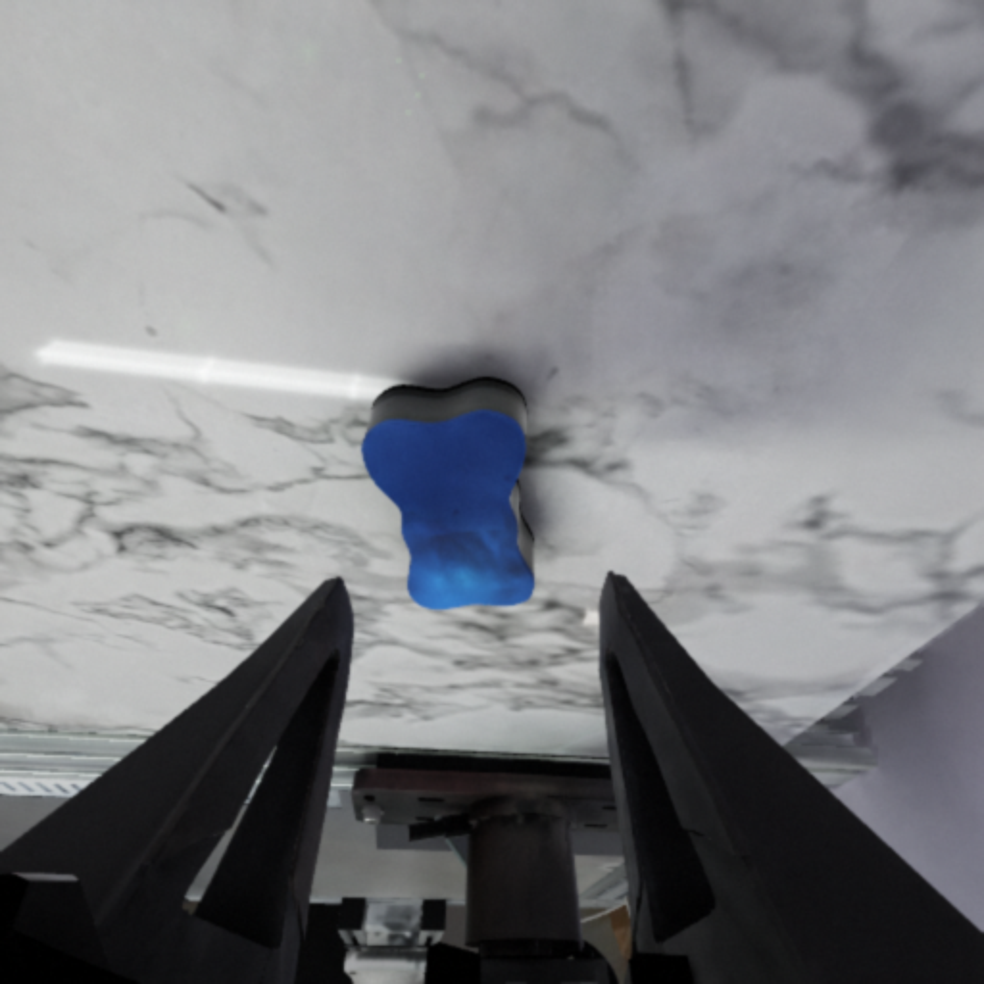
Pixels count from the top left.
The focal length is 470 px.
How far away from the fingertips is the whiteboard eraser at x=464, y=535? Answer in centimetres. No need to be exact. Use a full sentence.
The whiteboard eraser at x=464, y=535 sits 2 centimetres from the gripper's fingertips.
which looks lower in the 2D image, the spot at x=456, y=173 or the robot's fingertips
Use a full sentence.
In the 2D image, the robot's fingertips appear lower than the spot at x=456, y=173.
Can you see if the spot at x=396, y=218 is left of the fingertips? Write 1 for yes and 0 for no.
1
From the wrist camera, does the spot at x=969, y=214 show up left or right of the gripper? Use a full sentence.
Relative to my fingers, the spot at x=969, y=214 is on my right.
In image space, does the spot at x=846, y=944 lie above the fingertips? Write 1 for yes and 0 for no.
0.
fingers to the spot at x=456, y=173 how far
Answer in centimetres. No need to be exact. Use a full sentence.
The straight-line distance between the gripper tips and the spot at x=456, y=173 is 8 centimetres.
